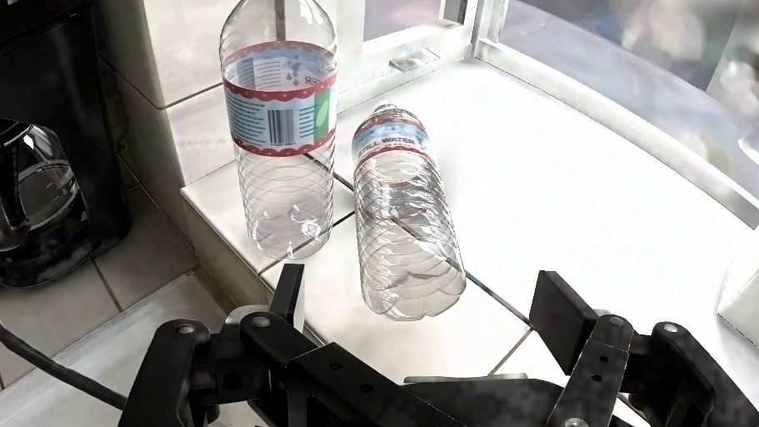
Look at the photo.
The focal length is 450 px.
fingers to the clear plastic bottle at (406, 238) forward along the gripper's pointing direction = 77 millimetres
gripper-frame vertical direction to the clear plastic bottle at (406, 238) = Down
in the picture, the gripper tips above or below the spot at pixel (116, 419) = Above
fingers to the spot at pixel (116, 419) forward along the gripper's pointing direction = 159 millimetres
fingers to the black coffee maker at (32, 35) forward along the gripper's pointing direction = 139 millimetres
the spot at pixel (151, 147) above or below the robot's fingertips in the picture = Above
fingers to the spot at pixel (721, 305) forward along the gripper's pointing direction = 84 millimetres
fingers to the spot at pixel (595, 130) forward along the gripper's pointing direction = 307 millimetres
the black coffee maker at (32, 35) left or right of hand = Left
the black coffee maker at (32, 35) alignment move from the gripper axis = Left 259 millimetres / up 126 millimetres
